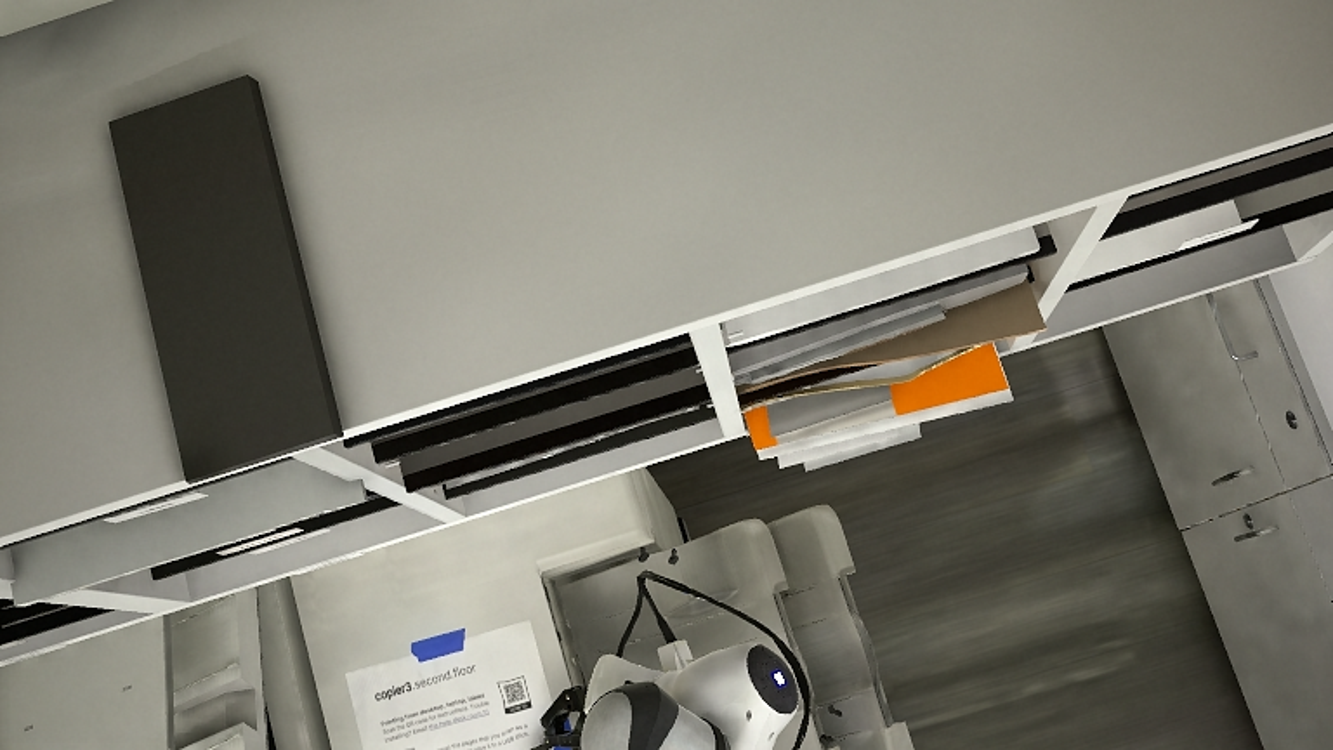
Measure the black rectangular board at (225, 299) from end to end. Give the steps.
True span ≈ 23.0 cm
Edges: (177, 99), (265, 460)
Apparent span = √((265 − 177)² + (460 − 99)²) = 372 px
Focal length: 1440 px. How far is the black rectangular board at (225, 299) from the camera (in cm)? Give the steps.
Distance from the camera = focal length × true span ÷ apparent span = 1440 × 23.0 ÷ 372 = 89.0 cm
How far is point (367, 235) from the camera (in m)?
0.85
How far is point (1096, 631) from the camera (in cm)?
249.3
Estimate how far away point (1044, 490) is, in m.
2.55
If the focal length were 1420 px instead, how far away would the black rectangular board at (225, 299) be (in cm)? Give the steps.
Distance from the camera = focal length × true span ÷ apparent span = 1420 × 23.0 ÷ 372 = 87.8 cm
